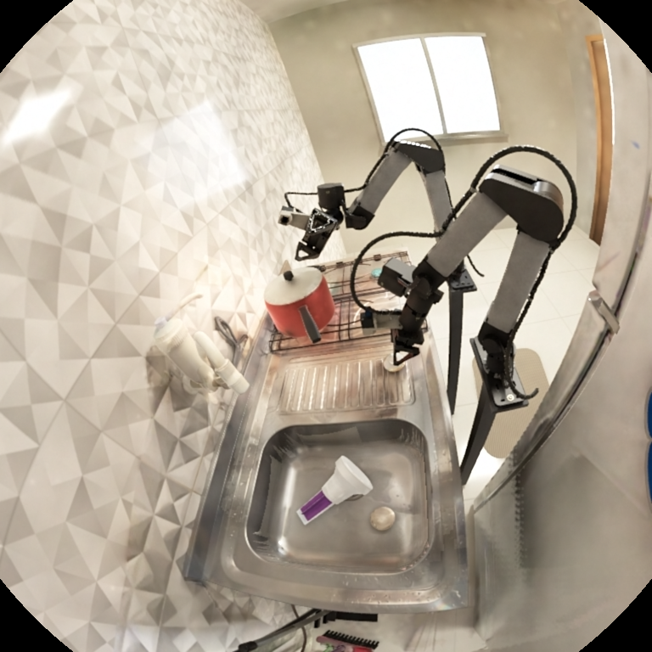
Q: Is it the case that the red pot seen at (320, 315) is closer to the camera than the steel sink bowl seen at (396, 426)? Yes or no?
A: no
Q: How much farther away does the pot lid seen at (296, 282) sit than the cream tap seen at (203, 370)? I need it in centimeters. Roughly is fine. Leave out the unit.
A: 28
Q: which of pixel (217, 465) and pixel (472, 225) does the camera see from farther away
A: pixel (217, 465)
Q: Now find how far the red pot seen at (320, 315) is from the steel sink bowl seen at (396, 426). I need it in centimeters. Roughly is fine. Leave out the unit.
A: 37
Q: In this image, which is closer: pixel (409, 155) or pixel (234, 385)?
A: pixel (234, 385)
